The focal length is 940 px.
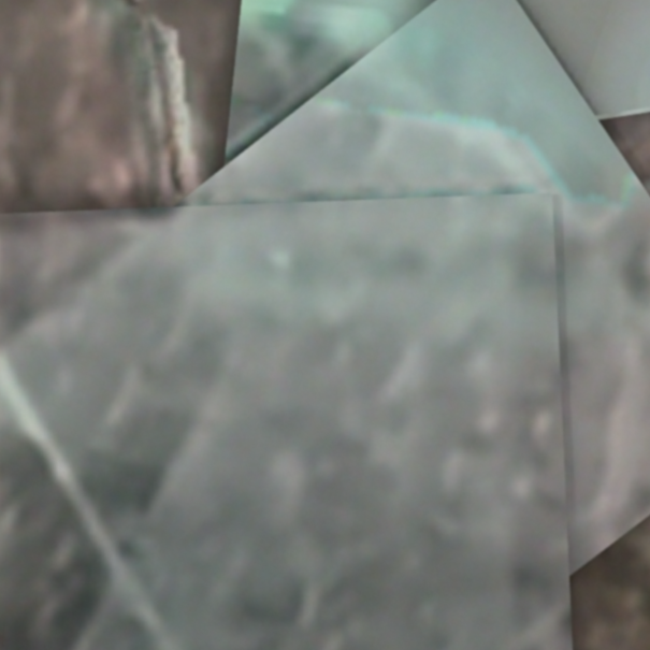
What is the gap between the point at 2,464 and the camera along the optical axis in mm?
116

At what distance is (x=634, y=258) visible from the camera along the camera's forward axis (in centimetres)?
12.2

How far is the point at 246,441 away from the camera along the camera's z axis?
0.384 feet

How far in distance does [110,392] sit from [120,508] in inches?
0.56

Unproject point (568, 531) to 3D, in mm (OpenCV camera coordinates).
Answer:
(31, 26, 122)

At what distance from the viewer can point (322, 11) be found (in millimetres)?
124

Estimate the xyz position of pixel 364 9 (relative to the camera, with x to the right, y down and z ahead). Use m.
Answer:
(0.005, -0.042, 0.124)

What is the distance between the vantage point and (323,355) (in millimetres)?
117

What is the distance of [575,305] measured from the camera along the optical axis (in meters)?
0.122

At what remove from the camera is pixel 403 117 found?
12.1cm

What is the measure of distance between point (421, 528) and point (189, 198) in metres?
0.050

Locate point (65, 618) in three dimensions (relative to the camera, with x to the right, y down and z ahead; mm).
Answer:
(-32, 36, 116)

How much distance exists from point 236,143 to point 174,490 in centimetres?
4.5

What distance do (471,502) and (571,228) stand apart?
37 millimetres

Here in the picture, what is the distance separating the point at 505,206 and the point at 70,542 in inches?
2.67

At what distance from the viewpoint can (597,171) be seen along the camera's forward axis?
4.80 inches

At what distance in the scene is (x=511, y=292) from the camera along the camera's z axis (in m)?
0.118

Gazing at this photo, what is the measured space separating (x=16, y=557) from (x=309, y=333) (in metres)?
0.045
